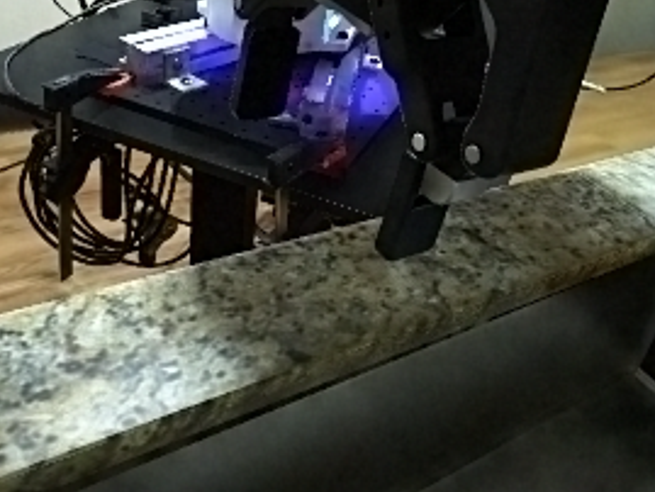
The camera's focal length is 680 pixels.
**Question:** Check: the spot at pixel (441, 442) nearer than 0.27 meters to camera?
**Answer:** No.

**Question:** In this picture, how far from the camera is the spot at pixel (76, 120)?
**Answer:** Around 0.700 meters.

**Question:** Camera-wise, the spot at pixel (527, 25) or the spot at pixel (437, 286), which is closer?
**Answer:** The spot at pixel (527, 25), it seems.

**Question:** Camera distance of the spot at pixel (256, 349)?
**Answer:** Maybe 0.323 meters.

